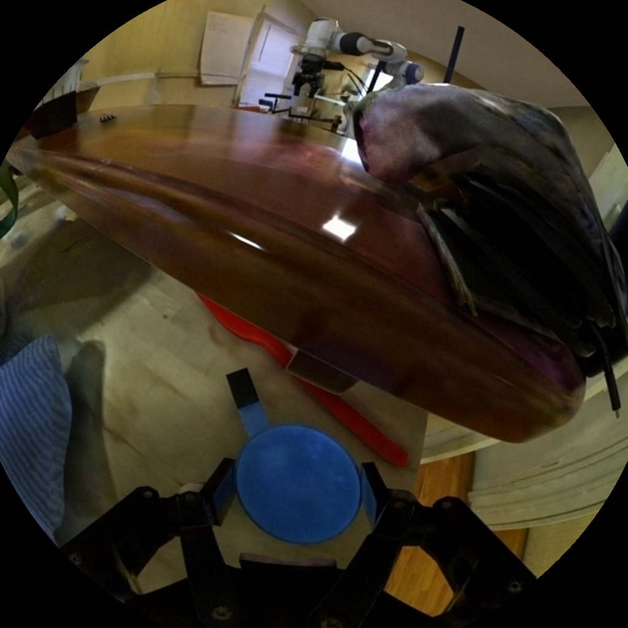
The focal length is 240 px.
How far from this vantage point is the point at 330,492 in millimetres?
124

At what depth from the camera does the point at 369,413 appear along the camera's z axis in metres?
0.201

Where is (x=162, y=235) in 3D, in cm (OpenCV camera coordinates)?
(-5.6, -2.9, 7.2)

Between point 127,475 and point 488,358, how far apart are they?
0.734ft

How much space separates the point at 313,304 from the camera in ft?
0.223

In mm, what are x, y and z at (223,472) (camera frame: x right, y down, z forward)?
(-45, 79, 95)

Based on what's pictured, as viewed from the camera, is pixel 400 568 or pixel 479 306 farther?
pixel 400 568

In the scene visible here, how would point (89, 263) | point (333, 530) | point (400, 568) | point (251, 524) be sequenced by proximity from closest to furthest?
point (333, 530) < point (251, 524) < point (89, 263) < point (400, 568)

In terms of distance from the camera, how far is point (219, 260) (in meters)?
0.070

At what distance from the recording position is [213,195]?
6.8 centimetres

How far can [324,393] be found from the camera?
0.191 m

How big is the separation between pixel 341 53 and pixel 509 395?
100.9cm

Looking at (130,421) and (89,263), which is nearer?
(130,421)

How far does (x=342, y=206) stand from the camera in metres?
0.086

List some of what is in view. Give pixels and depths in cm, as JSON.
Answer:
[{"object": "long red utensil", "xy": [346, 414], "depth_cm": 18.4}, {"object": "crumpled bag", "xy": [524, 207], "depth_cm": 5.6}, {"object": "blue container", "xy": [270, 485], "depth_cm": 12.4}]

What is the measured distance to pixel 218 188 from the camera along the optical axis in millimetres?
71

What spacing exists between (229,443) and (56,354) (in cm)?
15.8

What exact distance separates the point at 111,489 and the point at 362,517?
0.194 metres
